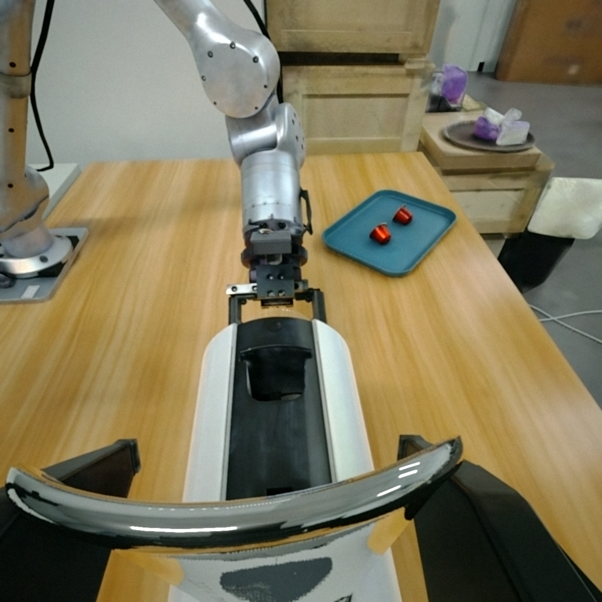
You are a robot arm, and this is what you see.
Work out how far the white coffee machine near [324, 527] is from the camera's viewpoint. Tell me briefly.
It's about 2.7 centimetres away.
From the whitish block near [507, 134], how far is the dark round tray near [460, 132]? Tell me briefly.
Just about 15.3 centimetres.
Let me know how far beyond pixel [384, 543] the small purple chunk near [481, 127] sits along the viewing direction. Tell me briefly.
The small purple chunk near [481, 127] sits 115.2 centimetres further back.
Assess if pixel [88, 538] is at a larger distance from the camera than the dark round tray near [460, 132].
nope
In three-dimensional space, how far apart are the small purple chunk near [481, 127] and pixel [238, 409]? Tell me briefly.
Just about 132.5 centimetres.
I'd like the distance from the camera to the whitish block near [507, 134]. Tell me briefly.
It's about 117.9 centimetres away.
